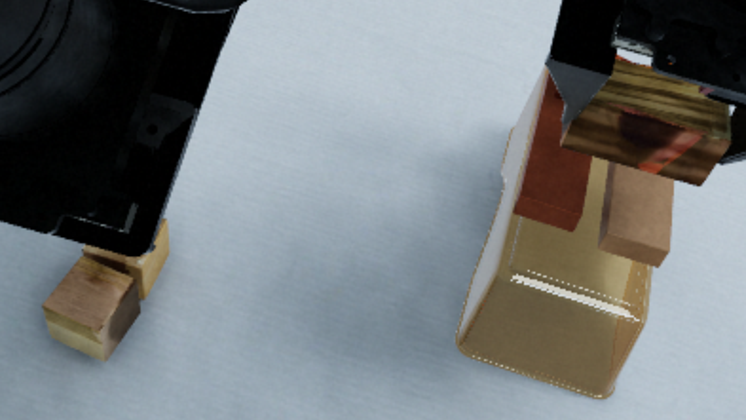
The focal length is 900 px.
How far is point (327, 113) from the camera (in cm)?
52.7
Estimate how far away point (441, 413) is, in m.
0.42
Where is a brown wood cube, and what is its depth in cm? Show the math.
Position in the image: (74, 303)
Edge pixels: (66, 345), (117, 271)
Apparent size = sqrt((117 - 66)^2 + (345 - 271)^2) = 90 px
Real size: about 4.0 cm
Distance from the camera = focal length * real size / apparent size = 900 * 4.0 / 90 = 40.0 cm
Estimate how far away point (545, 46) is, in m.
0.60
